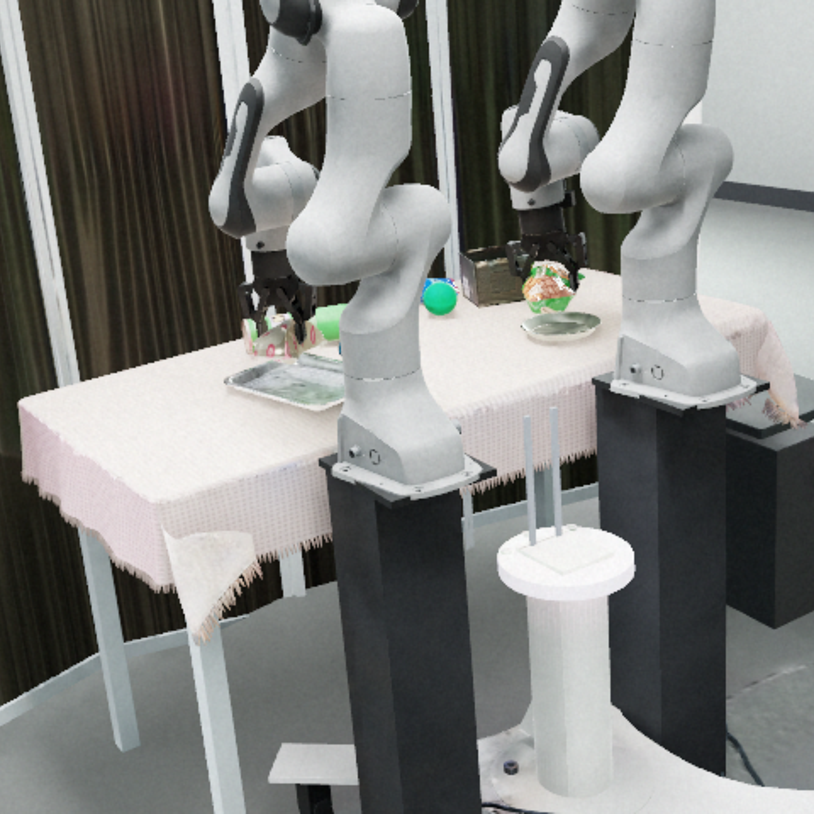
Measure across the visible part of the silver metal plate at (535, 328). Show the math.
True size ≈ 13.6 cm
Opposite edges: (521, 326), (598, 326)
Size in pixels = 598 − 521 = 77 px
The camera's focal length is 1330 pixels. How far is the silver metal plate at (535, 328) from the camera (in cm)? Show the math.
Distance from the camera = focal length × true size ÷ size in pixels = 1330 × 13.6 ÷ 77 = 234.9 cm
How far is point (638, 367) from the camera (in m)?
2.047
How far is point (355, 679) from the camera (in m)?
2.067
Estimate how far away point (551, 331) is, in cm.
240.4
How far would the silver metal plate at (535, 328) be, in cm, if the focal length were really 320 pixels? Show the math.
Distance from the camera = focal length × true size ÷ size in pixels = 320 × 13.6 ÷ 77 = 56.5 cm
